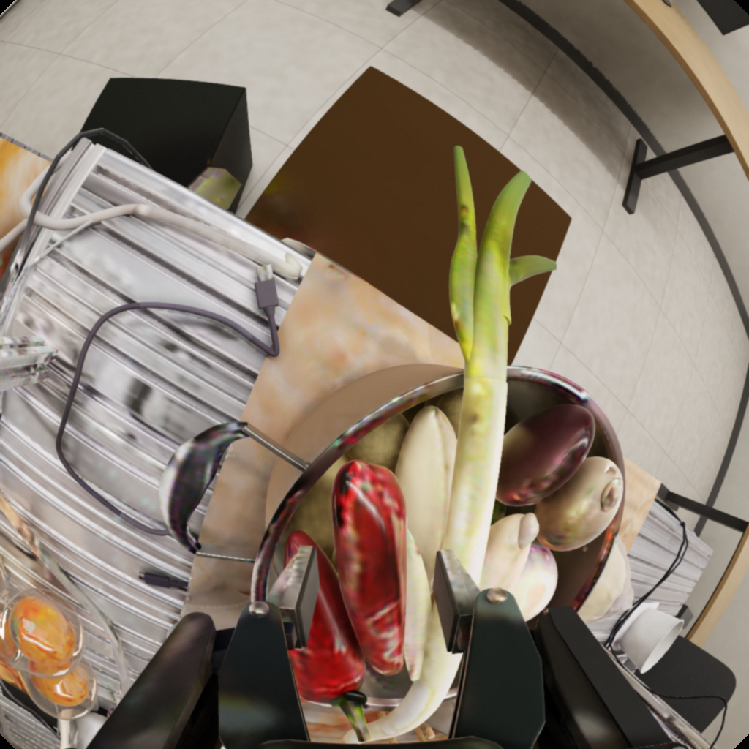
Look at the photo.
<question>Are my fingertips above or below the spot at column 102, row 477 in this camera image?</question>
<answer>below</answer>
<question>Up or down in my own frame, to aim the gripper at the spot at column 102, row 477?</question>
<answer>down</answer>
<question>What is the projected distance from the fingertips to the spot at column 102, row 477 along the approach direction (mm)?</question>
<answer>107 millimetres</answer>
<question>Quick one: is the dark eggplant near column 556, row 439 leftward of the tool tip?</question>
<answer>no</answer>
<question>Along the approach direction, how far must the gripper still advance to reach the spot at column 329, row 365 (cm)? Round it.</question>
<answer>16 centimetres</answer>
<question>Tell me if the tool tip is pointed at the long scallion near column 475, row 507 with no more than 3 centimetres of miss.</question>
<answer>no</answer>
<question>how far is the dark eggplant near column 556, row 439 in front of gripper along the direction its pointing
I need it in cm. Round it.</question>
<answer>4 centimetres</answer>
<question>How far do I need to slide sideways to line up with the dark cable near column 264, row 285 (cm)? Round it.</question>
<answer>left 8 centimetres</answer>
